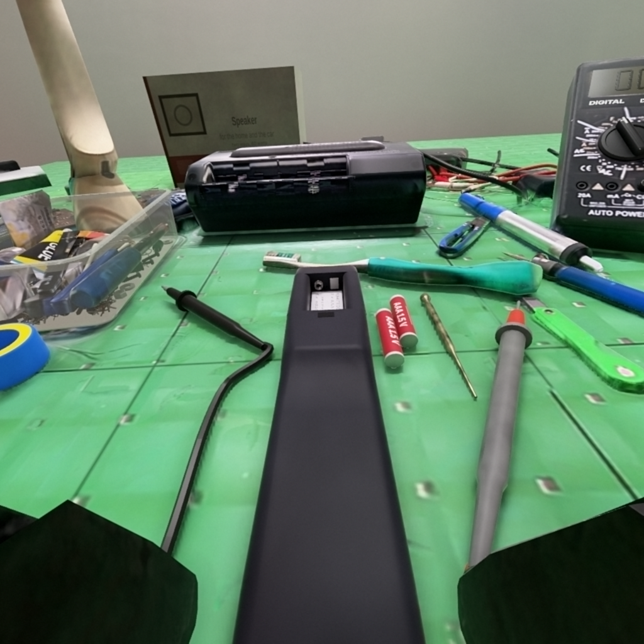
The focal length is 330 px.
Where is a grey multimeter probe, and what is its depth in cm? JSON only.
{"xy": [492, 485], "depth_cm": 10.9}
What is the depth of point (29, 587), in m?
0.033
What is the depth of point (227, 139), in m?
0.486
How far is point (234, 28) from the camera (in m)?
0.798
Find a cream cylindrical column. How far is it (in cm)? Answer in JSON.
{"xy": [61, 62], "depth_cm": 28.5}
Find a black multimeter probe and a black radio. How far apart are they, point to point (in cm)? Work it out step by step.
Black multimeter probe: pixel (195, 306), depth ~ 21.1 cm
Black radio: pixel (309, 187), depth ~ 31.1 cm
Gap in the image plane ~ 13.7 cm
Depth gap = 31.1 - 21.1 = 10.0 cm
Total distance = sqrt(gap in the image plane**2 + depth gap**2) = sqrt(13.7**2 + 10.0**2) = 17.0 cm
